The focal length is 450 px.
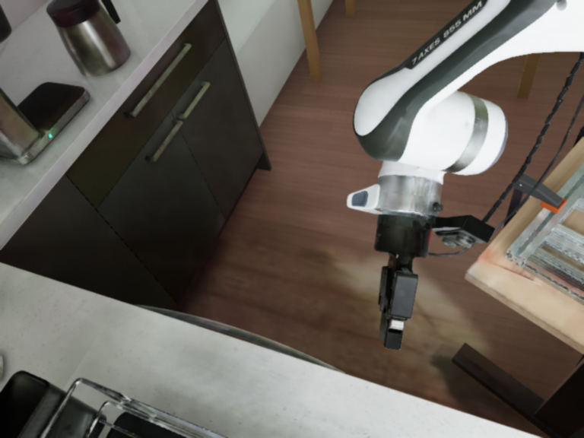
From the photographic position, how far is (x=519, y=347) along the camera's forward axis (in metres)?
1.486

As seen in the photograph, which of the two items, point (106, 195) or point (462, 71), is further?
point (106, 195)

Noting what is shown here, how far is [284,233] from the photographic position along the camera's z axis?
194.6cm

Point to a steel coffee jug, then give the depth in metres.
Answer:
(84, 20), 1.142 metres

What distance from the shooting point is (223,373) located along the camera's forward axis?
2.197 feet

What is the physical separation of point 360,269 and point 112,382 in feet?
3.963

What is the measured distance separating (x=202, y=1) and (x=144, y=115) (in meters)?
0.442

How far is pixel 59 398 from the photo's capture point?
513 mm

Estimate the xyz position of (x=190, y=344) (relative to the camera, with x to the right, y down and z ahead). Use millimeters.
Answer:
(-160, 197, 708)

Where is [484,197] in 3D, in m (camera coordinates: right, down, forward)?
(0.799, -0.090, 1.863)

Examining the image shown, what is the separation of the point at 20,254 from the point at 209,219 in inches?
31.05

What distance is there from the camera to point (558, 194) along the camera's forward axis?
904 millimetres

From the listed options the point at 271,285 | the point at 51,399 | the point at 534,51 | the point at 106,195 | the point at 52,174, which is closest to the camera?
the point at 534,51

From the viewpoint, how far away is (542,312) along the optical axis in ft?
2.673

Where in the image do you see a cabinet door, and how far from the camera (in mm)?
(172, 200), 1515 mm

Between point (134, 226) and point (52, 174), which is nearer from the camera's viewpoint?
point (52, 174)

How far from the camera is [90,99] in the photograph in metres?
1.182

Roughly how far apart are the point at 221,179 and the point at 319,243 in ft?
1.586

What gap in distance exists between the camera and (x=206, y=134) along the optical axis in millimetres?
1623

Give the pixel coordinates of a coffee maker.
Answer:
(52, 113)
